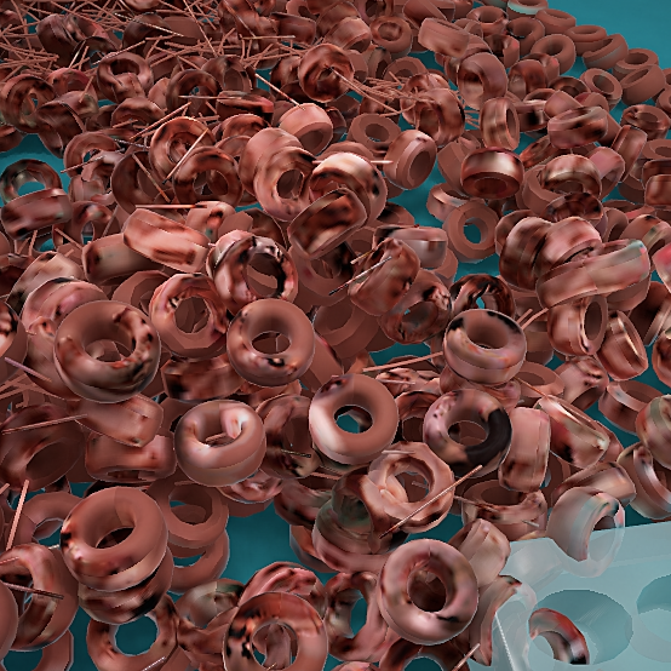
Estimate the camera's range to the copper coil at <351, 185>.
265 mm

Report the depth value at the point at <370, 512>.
230 mm

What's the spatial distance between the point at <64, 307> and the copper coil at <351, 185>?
101 mm

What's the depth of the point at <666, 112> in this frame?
456 mm

